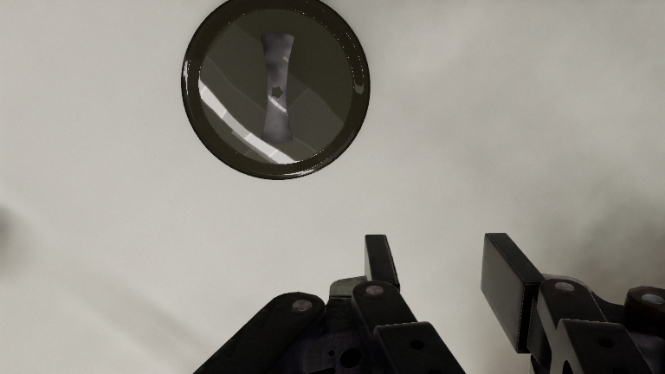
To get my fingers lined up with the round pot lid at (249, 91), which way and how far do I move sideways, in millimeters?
Left 81 millimeters
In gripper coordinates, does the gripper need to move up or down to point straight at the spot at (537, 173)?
Down
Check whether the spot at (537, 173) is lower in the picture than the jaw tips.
No
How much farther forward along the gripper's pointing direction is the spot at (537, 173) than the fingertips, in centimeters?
16.6 centimeters
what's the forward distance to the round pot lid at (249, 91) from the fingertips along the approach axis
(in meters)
0.139 meters
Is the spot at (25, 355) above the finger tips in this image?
No
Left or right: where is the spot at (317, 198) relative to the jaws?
Left
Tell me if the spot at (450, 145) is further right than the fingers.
Yes
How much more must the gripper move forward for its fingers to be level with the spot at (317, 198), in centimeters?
15.1 centimeters
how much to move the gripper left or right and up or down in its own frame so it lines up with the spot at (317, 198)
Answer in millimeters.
Left 43 millimeters; down 28 millimeters
